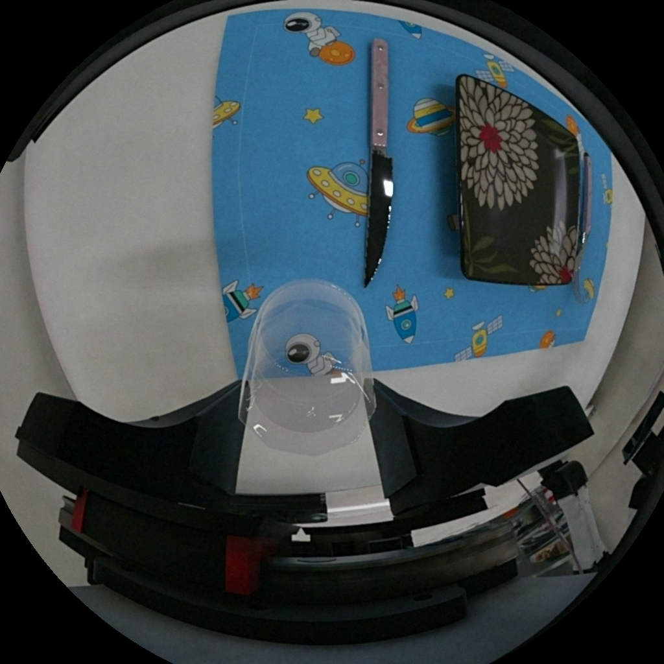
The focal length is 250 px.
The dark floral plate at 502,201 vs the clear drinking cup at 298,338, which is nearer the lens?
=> the clear drinking cup
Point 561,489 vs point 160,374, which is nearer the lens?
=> point 160,374
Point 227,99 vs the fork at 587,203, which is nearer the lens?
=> point 227,99
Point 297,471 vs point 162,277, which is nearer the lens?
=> point 162,277
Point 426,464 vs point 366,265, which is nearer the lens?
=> point 426,464
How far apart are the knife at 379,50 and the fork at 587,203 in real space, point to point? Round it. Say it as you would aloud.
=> thirty-two centimetres
